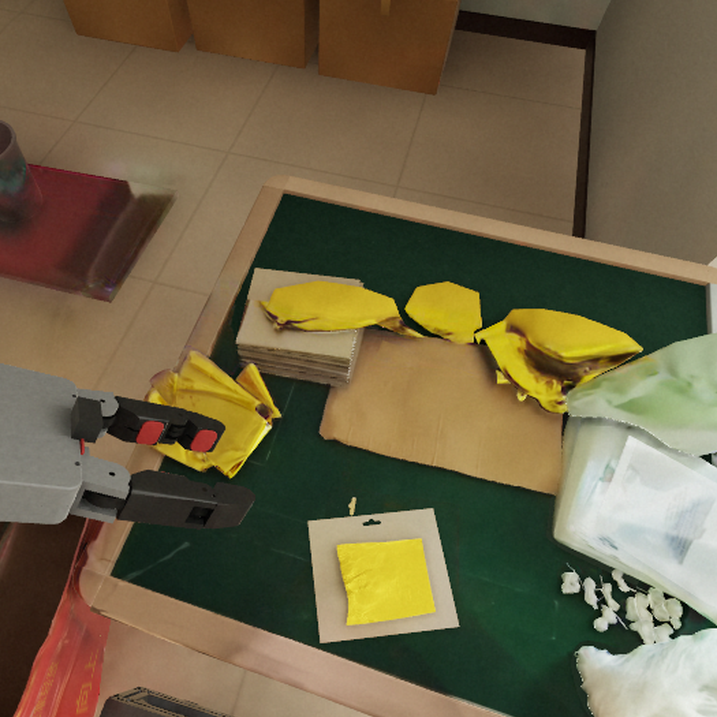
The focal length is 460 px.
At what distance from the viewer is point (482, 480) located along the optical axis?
74.5cm

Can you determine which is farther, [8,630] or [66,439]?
[8,630]

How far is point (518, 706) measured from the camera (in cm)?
58.7

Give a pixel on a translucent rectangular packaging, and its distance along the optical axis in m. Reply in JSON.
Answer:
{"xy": [676, 545], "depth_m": 0.679}

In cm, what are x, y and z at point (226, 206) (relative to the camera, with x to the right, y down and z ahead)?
(-58.5, -64.8, 202.9)

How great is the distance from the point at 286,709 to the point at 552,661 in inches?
32.82

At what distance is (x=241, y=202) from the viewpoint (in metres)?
2.049

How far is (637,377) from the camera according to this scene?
779 mm

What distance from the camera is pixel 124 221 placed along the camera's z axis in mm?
1899

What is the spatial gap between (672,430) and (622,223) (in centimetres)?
111.1

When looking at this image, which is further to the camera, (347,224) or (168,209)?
(168,209)

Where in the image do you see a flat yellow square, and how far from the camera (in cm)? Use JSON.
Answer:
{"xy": [403, 589], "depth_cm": 64.2}

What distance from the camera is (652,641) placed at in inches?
25.12

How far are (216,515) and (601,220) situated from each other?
1.834 metres

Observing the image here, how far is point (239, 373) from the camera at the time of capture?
2.639 ft

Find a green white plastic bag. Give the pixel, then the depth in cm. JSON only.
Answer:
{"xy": [708, 374], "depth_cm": 74.5}

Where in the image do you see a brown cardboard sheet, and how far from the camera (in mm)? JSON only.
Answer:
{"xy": [445, 398], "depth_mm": 811}

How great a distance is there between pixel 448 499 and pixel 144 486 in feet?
1.541

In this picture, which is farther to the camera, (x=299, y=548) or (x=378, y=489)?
(x=378, y=489)

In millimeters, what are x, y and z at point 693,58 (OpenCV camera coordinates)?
(943, -849, 1527)

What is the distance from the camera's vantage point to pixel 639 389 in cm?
77.3
